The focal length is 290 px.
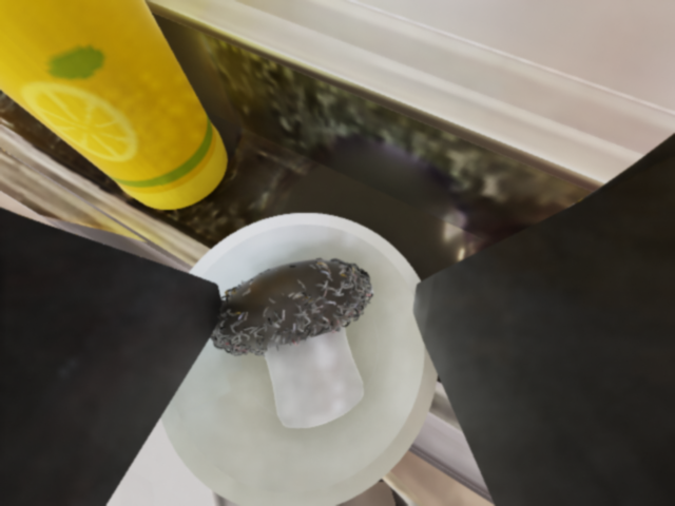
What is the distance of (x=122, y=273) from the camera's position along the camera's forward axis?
0.056 meters

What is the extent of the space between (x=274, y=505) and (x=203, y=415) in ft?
0.121

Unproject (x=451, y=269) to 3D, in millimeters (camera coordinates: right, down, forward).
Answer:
(27, 4, 68)

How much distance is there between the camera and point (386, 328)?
0.128 m

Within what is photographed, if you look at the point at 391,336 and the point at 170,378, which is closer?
the point at 170,378

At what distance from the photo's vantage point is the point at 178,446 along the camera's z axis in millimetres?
90

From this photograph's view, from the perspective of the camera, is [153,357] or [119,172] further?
[119,172]

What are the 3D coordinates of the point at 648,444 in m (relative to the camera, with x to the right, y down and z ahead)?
(0.029, 0.018, 0.028)

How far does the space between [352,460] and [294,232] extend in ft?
0.273

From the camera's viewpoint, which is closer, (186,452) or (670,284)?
(670,284)

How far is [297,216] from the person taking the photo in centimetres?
11.8

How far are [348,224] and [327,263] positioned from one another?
2.0 cm

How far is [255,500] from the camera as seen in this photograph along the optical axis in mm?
86

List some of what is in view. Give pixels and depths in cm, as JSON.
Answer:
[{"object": "scrubber", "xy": [265, 308], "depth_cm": 8.8}]

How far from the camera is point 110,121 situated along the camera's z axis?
0.106 meters

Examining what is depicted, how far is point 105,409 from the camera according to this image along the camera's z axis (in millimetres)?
53

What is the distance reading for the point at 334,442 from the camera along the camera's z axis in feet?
0.357

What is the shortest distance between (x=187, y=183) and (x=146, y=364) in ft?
0.359
